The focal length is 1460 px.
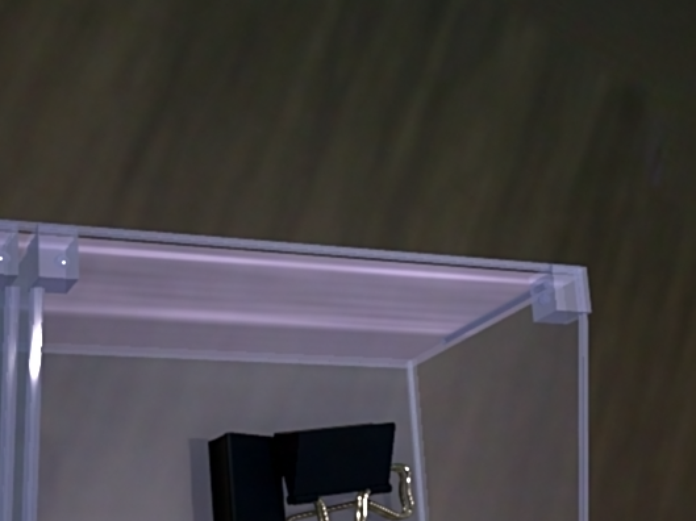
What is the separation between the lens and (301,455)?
9.28 inches

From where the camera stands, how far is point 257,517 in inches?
9.26

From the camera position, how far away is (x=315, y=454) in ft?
0.778

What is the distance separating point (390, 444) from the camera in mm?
245

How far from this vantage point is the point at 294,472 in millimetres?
236

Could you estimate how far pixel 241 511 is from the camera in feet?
0.764

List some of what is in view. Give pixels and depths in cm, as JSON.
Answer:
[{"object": "binder clip", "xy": [311, 459], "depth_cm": 23.7}]

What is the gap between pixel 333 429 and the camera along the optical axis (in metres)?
0.239
